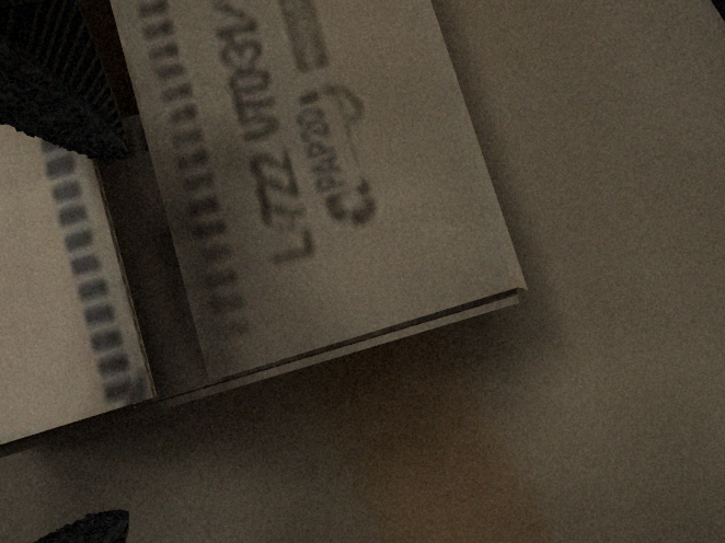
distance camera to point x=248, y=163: 198 millimetres
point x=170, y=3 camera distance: 204 millimetres
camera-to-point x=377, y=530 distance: 263 millimetres
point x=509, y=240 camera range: 190 millimetres
